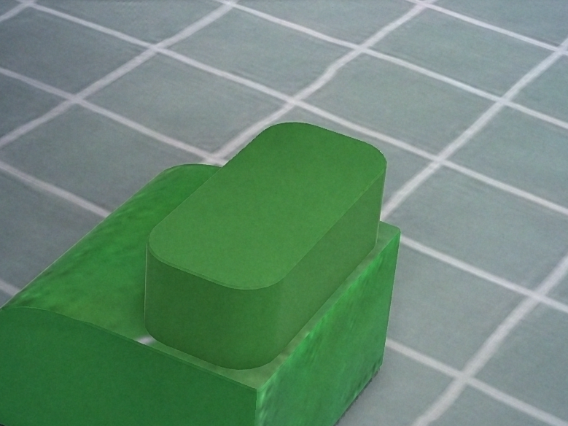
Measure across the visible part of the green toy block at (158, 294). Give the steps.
Physical size ≈ 8.0 cm
Edges: (15, 294), (392, 294)
Size in the image = 392 − 15 = 377 px
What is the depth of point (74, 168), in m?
0.422
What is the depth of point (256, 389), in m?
0.297
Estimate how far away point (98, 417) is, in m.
0.321
